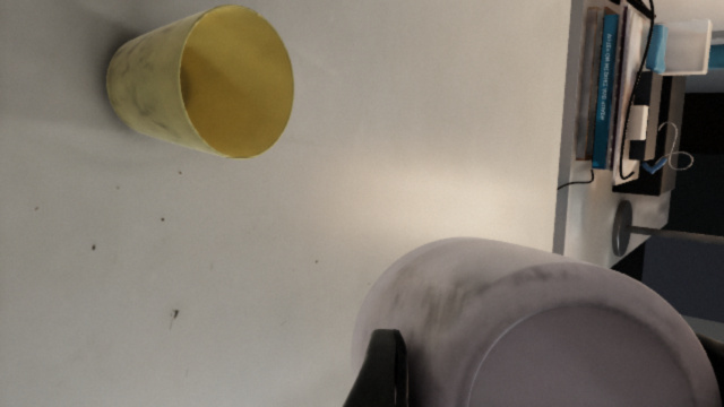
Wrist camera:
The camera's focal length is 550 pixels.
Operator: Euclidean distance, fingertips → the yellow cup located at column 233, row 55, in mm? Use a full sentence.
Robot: Right now, the yellow cup located at column 233, row 55 is 257 millimetres from the gripper tips.
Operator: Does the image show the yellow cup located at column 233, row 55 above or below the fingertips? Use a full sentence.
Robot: The yellow cup located at column 233, row 55 appears above the fingertips in the image.
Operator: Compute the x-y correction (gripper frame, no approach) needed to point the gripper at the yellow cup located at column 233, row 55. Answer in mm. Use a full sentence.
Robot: To line the gripper up with the yellow cup located at column 233, row 55 in its own frame, it should move 107 millimetres left and 53 millimetres up.
